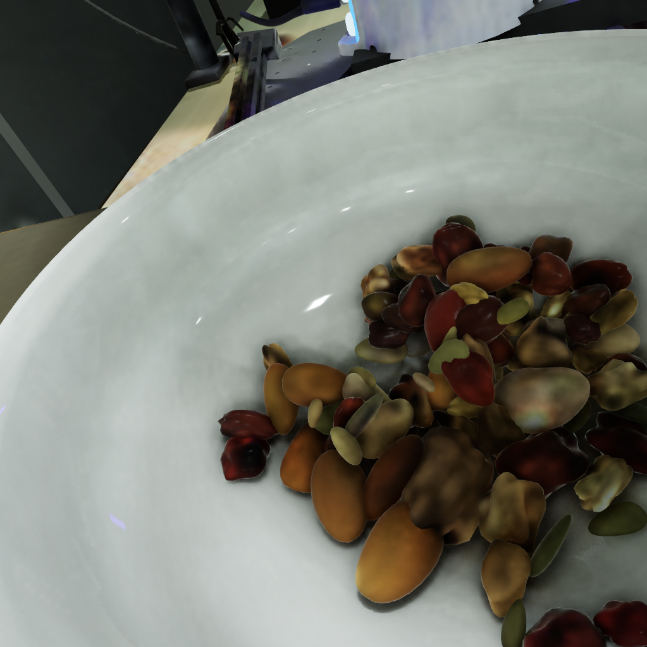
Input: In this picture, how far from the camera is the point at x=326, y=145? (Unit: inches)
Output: roughly 6.2 inches
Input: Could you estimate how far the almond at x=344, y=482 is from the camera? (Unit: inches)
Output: roughly 4.5 inches
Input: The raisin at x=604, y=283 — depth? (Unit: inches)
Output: roughly 4.9 inches
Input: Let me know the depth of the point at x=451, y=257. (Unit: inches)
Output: roughly 5.8 inches
